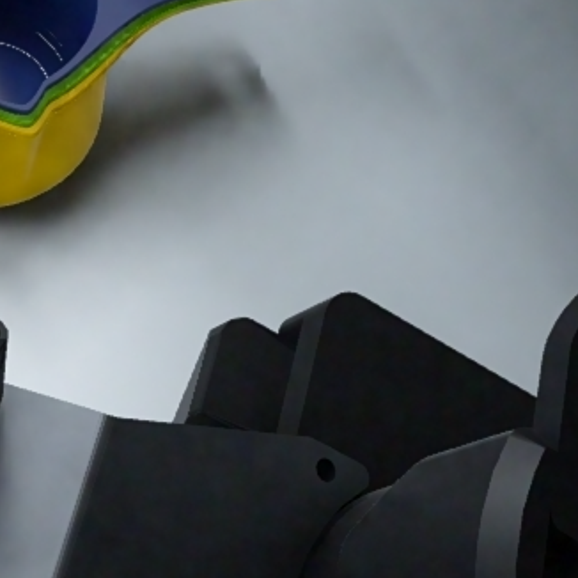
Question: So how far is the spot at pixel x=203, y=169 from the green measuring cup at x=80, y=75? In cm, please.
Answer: 6.9

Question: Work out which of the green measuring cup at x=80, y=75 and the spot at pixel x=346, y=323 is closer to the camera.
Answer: spot at pixel x=346, y=323

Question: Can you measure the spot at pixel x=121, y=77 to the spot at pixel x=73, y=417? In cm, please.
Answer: 30.9

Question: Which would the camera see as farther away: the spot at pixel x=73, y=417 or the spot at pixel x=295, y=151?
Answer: spot at pixel x=295, y=151

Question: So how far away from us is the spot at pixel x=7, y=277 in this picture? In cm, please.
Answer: 44.4

